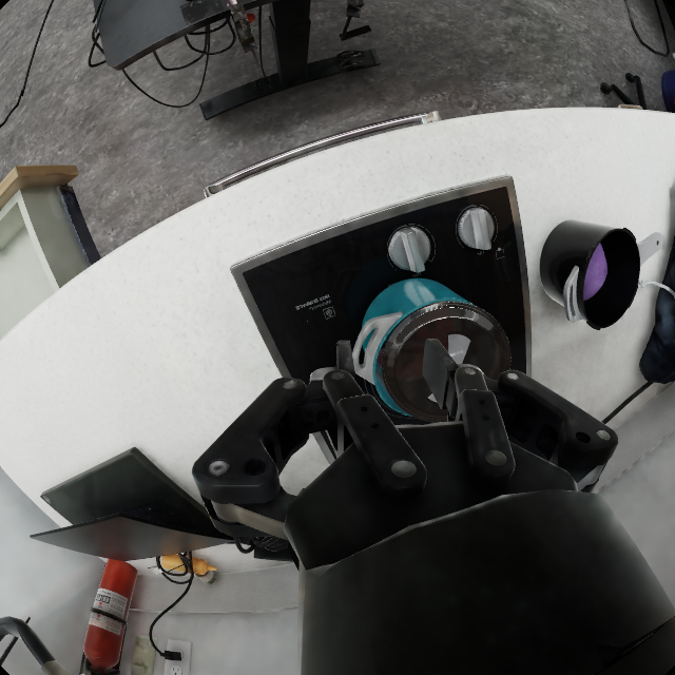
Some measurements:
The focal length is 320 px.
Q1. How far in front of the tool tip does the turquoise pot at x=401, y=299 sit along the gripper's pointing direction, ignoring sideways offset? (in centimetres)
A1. ~9.7 cm

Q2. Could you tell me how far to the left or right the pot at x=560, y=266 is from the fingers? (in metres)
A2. 0.212 m right

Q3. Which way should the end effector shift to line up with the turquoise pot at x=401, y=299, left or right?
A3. right

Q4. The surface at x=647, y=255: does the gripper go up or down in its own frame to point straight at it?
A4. up

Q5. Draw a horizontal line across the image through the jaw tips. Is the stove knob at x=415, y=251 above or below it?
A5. above

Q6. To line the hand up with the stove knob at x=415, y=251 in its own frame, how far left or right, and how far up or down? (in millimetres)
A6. 45 mm right and 40 mm up

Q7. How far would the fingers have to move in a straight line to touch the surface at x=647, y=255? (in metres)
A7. ~0.369 m

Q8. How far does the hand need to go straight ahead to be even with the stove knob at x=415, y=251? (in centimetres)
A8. ~12.8 cm

